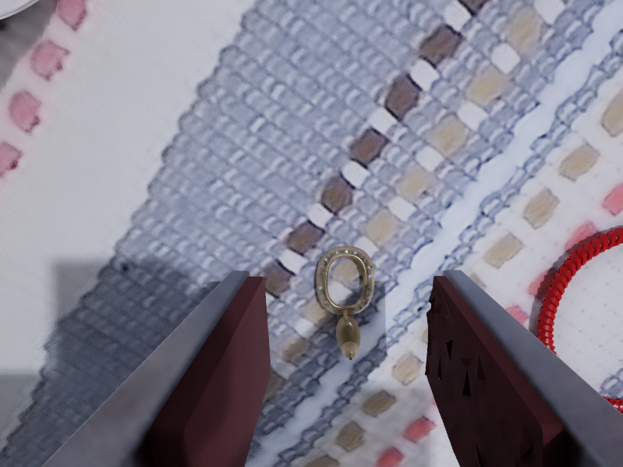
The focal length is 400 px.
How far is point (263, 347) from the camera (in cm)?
7.4
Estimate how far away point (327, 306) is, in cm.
10.1
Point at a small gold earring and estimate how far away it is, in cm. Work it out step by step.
Location: (349, 346)
Edge pixels: (345, 245), (345, 355)
Span in pixels = 355 - 245 = 110 px
Actual span: about 2.7 cm
Distance from the camera = focal length * actual span / span in pixels = 400 * 2.7 / 110 = 9.8 cm
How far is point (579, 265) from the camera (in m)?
0.096
